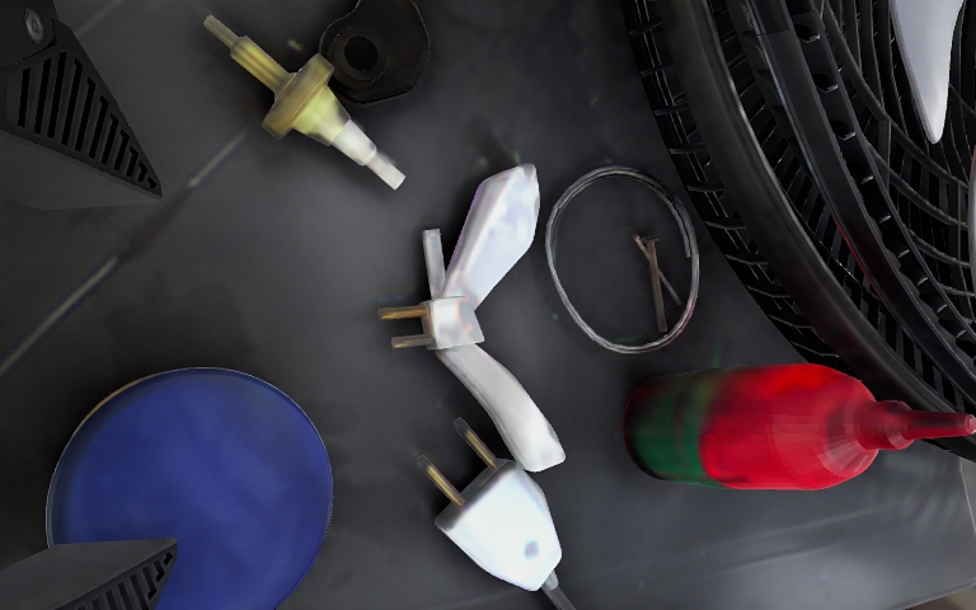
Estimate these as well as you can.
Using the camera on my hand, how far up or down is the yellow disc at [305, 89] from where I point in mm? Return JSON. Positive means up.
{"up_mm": 83}
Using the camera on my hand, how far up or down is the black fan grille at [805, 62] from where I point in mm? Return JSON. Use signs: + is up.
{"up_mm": 82}
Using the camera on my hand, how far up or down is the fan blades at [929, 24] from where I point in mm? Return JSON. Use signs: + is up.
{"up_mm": 100}
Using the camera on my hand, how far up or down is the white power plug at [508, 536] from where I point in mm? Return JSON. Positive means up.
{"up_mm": -58}
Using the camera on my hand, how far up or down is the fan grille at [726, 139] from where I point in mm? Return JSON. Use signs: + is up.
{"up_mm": 73}
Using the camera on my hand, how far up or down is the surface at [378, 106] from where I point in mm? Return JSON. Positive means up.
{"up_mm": 89}
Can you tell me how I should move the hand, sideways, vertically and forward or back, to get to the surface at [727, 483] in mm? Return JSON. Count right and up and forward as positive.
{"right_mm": 161, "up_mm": -40, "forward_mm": 102}
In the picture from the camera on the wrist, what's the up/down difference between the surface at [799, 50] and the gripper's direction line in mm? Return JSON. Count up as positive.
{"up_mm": 85}
